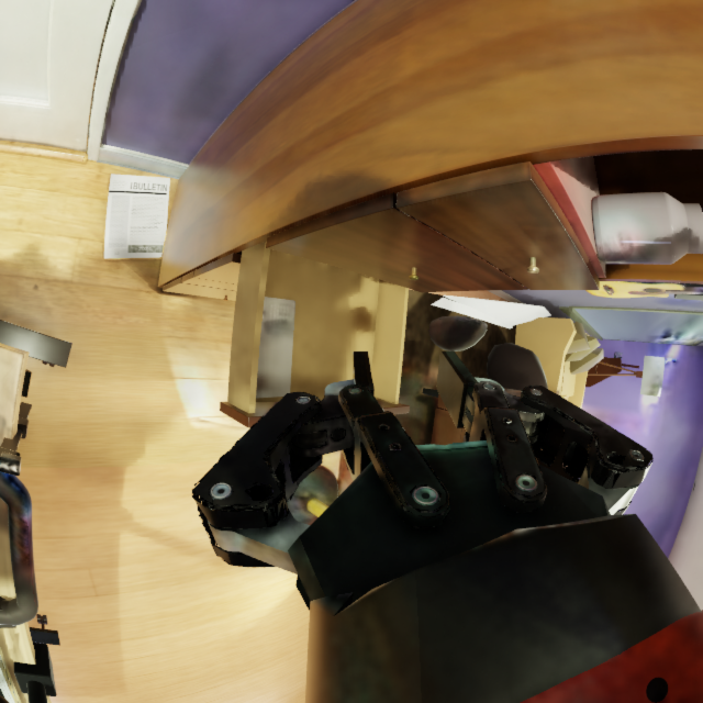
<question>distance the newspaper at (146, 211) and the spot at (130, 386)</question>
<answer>Roughly 56.7 cm</answer>
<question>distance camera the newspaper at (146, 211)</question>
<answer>Roughly 92.3 cm</answer>
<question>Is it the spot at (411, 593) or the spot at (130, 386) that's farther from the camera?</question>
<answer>The spot at (130, 386)</answer>
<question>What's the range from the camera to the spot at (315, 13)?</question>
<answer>Roughly 37.0 cm</answer>
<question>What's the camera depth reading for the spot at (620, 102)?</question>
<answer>Roughly 12.6 cm</answer>
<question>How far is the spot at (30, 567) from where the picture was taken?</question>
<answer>Roughly 20.9 cm</answer>
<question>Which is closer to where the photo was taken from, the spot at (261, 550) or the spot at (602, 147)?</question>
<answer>The spot at (261, 550)</answer>
